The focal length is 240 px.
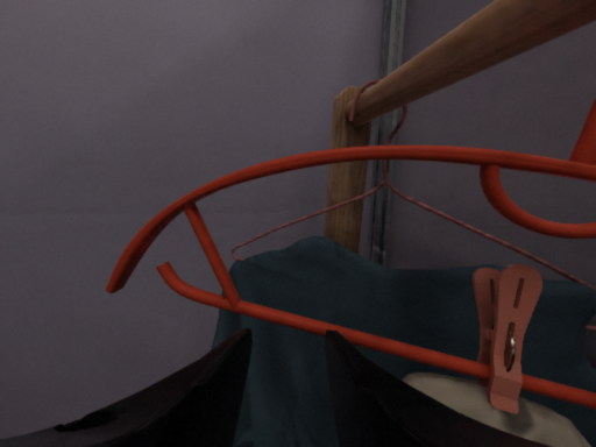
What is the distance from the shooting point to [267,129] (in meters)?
0.49

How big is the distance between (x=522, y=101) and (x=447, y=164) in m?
0.11

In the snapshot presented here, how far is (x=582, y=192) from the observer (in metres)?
0.23

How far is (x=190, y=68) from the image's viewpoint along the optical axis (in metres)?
0.44

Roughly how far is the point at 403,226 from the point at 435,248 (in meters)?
0.09

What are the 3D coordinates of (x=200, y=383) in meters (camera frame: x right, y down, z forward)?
(-0.024, 0.040, 0.061)

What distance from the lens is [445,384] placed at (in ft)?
0.37

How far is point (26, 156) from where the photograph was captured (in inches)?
15.44

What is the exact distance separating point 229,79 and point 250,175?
1.450ft

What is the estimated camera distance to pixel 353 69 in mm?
492

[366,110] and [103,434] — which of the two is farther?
[366,110]

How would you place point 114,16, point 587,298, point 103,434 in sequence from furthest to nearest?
point 114,16, point 587,298, point 103,434

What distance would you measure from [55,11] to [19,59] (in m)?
0.09

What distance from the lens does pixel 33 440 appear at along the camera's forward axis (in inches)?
1.32

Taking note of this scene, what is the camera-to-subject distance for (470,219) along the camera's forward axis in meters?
0.34

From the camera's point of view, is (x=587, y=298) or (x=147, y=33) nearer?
(x=587, y=298)

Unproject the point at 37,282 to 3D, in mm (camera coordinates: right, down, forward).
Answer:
(-451, 102, 424)
